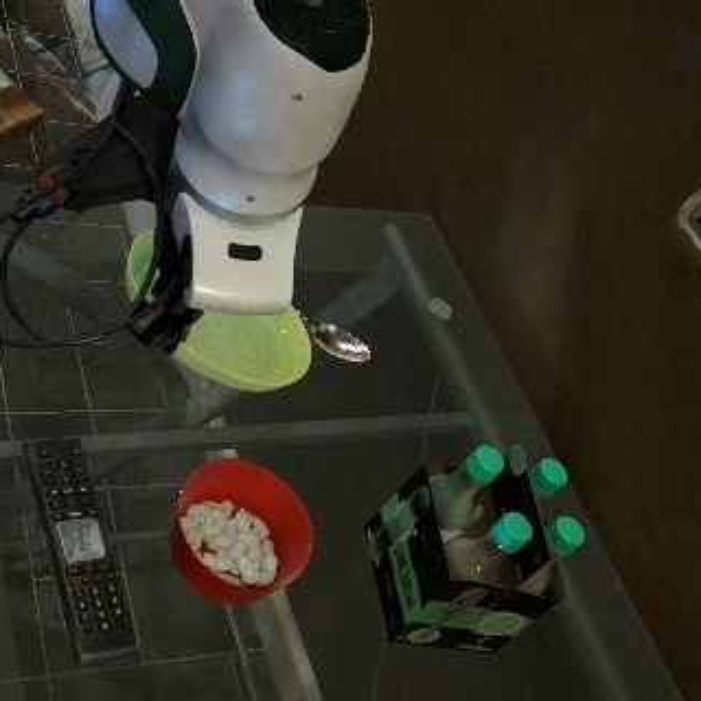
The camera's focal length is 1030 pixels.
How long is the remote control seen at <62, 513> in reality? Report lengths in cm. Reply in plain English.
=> My estimate is 18.6 cm.
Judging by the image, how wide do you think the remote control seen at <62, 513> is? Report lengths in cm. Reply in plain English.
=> It measures about 4.7 cm.
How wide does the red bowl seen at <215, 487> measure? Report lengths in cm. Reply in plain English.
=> I'd estimate 11.7 cm.
